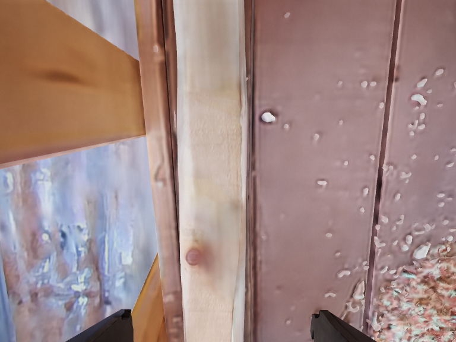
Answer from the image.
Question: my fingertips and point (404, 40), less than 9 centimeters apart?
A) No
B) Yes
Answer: A

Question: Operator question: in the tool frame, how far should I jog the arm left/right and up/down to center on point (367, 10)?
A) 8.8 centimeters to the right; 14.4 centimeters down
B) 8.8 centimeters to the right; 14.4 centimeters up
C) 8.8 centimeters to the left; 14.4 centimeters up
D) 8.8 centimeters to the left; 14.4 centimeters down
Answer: B

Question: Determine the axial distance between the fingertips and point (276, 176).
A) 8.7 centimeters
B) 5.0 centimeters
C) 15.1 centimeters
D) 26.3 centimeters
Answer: A

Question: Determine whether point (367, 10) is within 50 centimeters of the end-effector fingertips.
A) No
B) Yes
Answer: B

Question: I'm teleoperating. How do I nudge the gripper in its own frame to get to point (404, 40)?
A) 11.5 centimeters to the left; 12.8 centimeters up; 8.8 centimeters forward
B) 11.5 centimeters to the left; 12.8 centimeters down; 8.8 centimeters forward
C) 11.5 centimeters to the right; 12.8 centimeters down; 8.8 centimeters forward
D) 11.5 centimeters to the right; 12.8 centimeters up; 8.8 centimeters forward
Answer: D

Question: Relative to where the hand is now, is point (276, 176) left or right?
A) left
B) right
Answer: B

